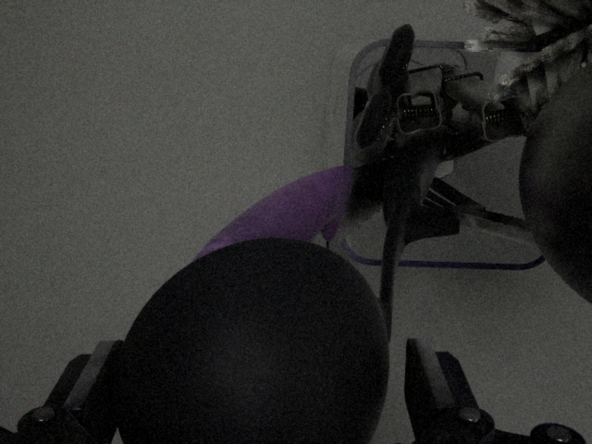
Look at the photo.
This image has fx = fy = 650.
Query: How far is it from pixel [252, 439] over to the black ladle located at [194, 346] in m? Number only.
Result: 0.027
Query: Less than 0.22m from the camera: is that where the black ladle located at [194, 346] is? Return a boolean.
Result: True
Query: How far away does pixel [522, 35] sit from the point where this was shot in m? Number only.
Result: 0.242
Query: Give an estimate of the distance between pixel [53, 393] and pixel [453, 137]. Measure in m. Number only.
Result: 0.314
Query: which is nearer, pixel [53, 393] or pixel [439, 101]
Result: pixel [53, 393]
Query: What's the camera depth reading for pixel [453, 137] in m? Number only.
Result: 0.419
Query: If I'm looking through this camera, how far away is pixel [328, 254] in m? Number only.
Result: 0.189
Query: Checking: how far is pixel [272, 346] from my camera right now in m? Number only.
Result: 0.164
